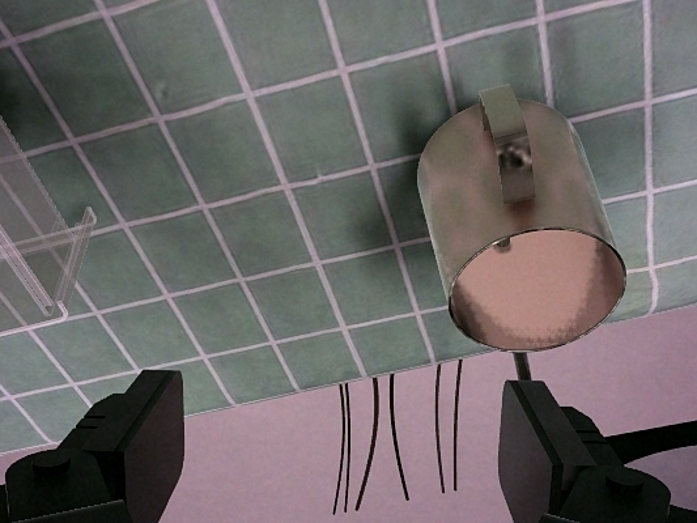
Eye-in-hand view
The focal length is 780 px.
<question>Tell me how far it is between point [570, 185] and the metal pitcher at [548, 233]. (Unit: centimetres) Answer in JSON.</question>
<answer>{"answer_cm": 7}</answer>
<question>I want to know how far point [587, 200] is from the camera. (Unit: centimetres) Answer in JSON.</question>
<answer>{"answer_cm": 28}</answer>
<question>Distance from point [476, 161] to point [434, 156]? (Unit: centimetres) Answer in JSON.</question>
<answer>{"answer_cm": 3}</answer>
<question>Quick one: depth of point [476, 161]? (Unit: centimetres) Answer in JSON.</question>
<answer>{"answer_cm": 29}</answer>
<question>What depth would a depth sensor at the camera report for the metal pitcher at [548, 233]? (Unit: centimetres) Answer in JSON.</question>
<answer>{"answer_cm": 35}</answer>
